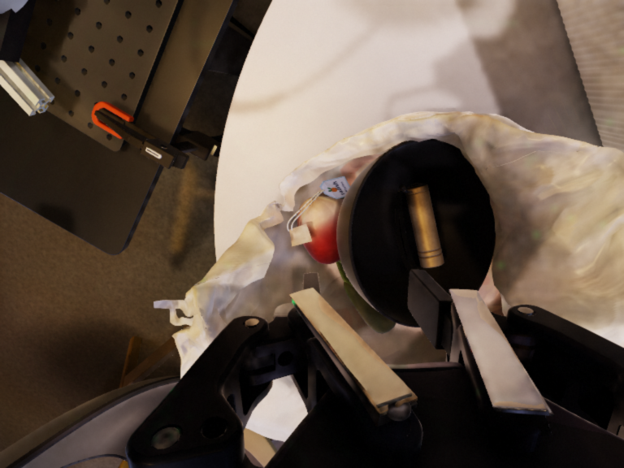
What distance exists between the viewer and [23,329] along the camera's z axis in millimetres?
1536

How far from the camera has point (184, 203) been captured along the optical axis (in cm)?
122.4

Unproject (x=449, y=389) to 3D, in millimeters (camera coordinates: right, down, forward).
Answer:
(36, 41, 89)

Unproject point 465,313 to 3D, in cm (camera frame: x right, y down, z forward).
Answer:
(4.8, 2.5, 10.5)

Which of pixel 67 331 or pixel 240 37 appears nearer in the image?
pixel 240 37

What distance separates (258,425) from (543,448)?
0.257 meters

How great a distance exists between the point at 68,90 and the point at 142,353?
140.2 cm

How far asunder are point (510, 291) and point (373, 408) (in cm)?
21.8

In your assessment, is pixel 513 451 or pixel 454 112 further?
pixel 454 112

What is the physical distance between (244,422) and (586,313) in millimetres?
217

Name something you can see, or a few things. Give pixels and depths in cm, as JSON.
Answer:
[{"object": "small torch", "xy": [418, 201], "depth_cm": 34.5}]

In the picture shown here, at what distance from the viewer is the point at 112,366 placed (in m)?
1.557

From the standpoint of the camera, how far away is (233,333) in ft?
0.363

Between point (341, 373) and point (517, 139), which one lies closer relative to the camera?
point (341, 373)

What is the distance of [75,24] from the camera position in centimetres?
36.1

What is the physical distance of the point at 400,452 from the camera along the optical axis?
66 millimetres

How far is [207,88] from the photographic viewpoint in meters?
1.072

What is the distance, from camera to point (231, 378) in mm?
95
